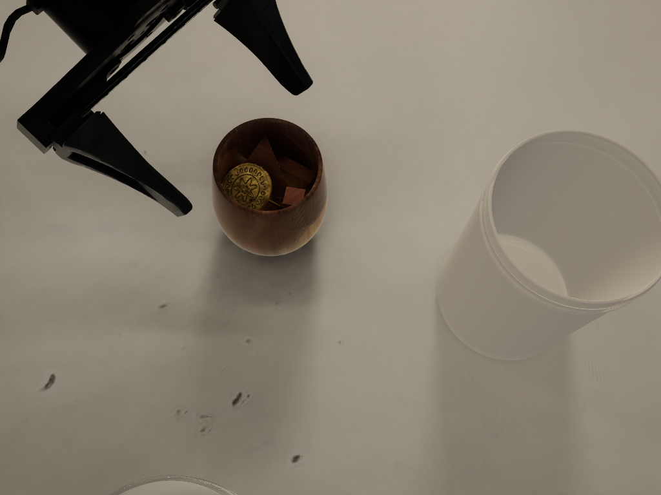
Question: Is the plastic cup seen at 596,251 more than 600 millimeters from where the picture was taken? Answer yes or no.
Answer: No.

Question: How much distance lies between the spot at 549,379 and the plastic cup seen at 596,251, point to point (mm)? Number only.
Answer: 93

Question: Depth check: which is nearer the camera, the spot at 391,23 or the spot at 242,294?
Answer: spot at 242,294

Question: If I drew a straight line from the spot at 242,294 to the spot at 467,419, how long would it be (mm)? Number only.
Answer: 170

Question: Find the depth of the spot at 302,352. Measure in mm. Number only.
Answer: 451

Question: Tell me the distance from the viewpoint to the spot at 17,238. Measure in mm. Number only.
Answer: 470

